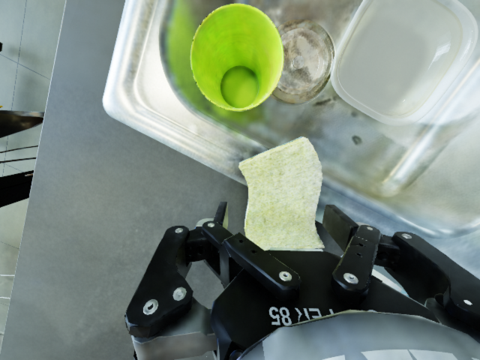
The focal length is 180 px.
Query: How far should you strafe to line up with the green cup at (247, 75)? [cm] Tell me briefly.
Result: 2.4 centimeters to the left.
Query: Want to know: the translucent lid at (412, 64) or pixel (175, 160), nearer the gripper tips? Answer in a sentence.
Result: Closer one's pixel (175, 160).
Query: My fingers vs pixel (67, 130): how far apart, left to right? [cm] Tell me briefly.
Result: 20.1 centimeters to the left, roughly.
Query: Estimate the left/right move needed to align the gripper with pixel (211, 49). [cm] Answer in a sentence.
Result: My estimate is 6.5 centimeters to the left.
Query: Work out how far the green cup at (247, 75) is from the camera's viewpoint. [cm] Answer in a sentence.
Result: I'd estimate 26.5 centimeters.
Query: What's the range from the camera to pixel (211, 49)? [cm] Tell me briefly.
Result: Roughly 19.4 centimeters from the viewpoint.
